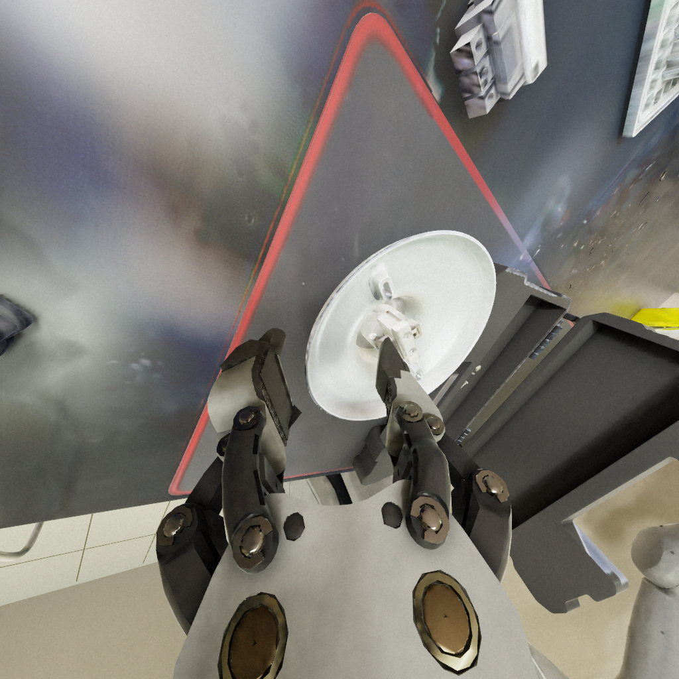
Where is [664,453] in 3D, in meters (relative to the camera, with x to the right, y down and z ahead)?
(0.292, 0.103, 0.193)

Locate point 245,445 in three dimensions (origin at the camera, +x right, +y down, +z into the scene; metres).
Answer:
(-0.028, 0.032, 0.065)

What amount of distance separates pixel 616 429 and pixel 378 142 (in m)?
0.37

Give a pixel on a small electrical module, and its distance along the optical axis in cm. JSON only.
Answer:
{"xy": [508, 50], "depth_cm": 9.8}

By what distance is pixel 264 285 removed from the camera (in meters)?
0.13

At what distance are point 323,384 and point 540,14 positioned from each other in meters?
0.20

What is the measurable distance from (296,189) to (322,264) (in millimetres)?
42

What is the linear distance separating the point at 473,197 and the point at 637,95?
144 mm

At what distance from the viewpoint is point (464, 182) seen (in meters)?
0.15

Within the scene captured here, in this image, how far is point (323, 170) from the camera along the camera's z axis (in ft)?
0.37

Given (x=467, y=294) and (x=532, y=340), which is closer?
(x=467, y=294)

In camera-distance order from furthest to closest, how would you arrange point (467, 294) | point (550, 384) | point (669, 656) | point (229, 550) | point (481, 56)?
point (669, 656) → point (550, 384) → point (467, 294) → point (481, 56) → point (229, 550)

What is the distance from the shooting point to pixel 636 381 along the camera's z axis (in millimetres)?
227

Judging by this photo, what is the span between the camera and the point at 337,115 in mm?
103

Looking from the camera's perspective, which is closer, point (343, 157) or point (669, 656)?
point (343, 157)

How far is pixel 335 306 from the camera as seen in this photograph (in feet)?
0.37

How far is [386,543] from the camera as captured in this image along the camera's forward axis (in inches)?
2.09

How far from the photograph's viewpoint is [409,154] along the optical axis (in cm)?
12.5
